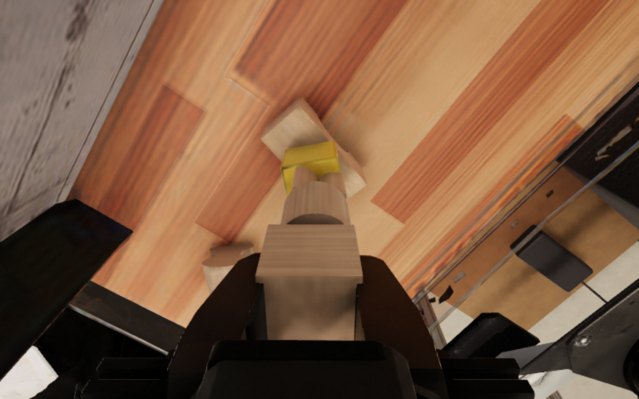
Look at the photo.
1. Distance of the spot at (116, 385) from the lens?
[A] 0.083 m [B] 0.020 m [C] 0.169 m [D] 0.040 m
A
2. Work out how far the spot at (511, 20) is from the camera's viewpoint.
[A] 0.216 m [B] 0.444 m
A
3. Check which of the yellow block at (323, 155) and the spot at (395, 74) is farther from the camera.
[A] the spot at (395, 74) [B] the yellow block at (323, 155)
A
